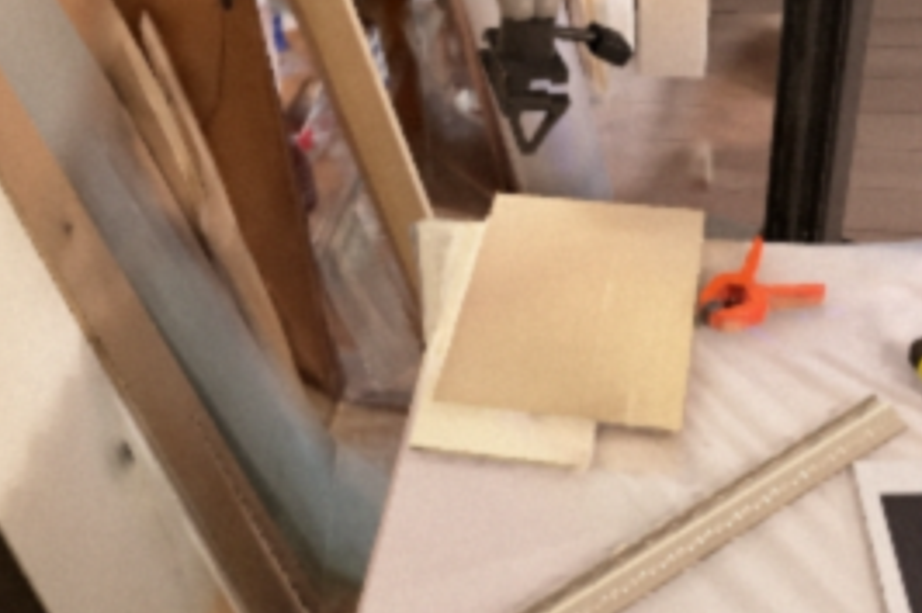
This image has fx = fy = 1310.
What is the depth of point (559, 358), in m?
1.15
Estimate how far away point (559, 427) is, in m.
1.09
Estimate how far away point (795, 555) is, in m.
0.98
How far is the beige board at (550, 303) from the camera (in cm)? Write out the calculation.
Actual span ~ 21.0 cm
Opposite edges: (464, 294), (692, 320)
Span in the image = sqrt((692 - 464)**2 + (320 - 294)**2) = 229 px
Depth = focal length * actual span / span in the image = 1310 * 21.0 / 229 = 120.1 cm
